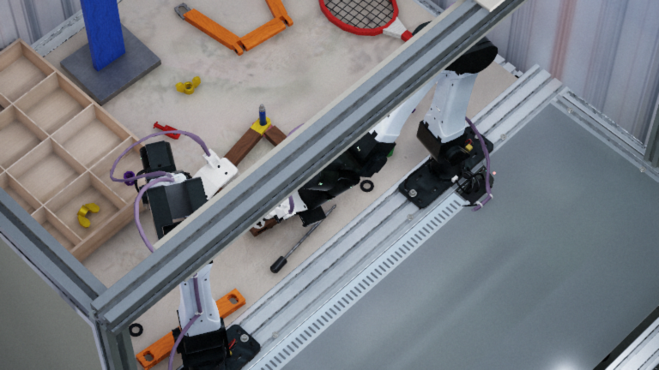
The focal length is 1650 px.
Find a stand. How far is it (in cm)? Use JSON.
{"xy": [100, 68], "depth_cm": 322.1}
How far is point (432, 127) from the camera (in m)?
2.967
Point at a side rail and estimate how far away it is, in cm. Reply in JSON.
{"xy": [246, 139], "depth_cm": 312.5}
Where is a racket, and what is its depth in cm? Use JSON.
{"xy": [392, 28], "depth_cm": 327.9}
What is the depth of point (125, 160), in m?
3.124
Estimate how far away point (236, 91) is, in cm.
321.7
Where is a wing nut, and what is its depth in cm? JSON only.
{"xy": [196, 82], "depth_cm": 320.2}
